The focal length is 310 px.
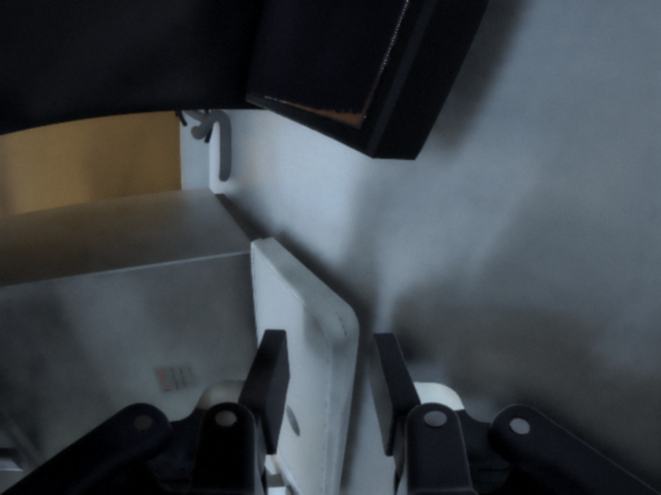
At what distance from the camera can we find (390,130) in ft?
0.110

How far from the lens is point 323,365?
10.7cm

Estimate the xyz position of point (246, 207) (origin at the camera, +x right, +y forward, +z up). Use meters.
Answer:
(-0.076, 0.273, 0.036)

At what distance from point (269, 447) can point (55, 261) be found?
0.591 ft

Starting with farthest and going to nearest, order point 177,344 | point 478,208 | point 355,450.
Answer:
1. point 177,344
2. point 355,450
3. point 478,208

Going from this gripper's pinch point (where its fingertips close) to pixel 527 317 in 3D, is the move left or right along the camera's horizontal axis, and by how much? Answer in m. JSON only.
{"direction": "right", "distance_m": 0.044}

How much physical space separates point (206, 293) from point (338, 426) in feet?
0.351

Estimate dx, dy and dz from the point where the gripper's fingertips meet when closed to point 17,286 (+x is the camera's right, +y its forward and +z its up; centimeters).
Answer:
(-17.7, 0.7, 1.5)

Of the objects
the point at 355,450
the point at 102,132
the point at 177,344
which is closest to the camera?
the point at 355,450

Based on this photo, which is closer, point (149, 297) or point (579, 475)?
point (579, 475)

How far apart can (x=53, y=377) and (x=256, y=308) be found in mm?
154

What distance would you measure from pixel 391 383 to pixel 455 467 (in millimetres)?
31

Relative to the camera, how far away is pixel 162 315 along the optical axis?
0.164m

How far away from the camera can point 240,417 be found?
0.187 ft

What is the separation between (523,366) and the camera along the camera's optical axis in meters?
0.060

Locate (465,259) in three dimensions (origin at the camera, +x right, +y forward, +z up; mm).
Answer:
(34, 74, -3)

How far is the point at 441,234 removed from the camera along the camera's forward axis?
0.265 feet

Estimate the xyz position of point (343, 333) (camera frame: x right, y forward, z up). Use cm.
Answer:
(0.4, 10.2, -2.9)

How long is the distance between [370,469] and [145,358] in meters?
0.150

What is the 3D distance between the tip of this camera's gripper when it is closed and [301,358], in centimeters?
2.9

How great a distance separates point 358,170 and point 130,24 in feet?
0.288

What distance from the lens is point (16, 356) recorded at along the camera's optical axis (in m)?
0.116

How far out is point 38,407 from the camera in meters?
0.130

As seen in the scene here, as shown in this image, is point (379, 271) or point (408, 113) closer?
point (408, 113)

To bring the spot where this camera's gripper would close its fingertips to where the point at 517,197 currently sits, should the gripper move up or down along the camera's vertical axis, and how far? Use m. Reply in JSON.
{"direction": "up", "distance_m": 0.048}

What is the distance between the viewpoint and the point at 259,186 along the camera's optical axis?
226 mm

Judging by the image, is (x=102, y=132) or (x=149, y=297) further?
(x=102, y=132)
